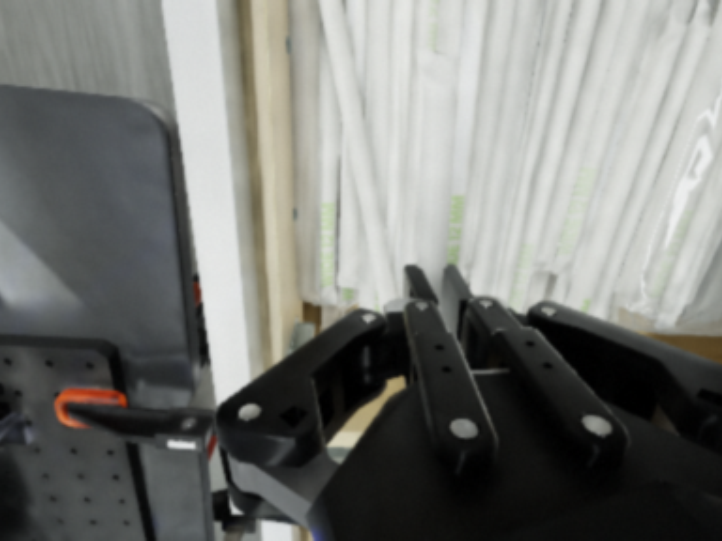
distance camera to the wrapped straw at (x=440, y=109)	14 cm
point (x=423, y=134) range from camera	14 cm
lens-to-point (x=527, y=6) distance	19 cm
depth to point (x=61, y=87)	88 cm
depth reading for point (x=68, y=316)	26 cm
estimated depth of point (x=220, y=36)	14 cm
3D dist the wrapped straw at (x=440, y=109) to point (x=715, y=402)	11 cm
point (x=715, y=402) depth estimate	9 cm
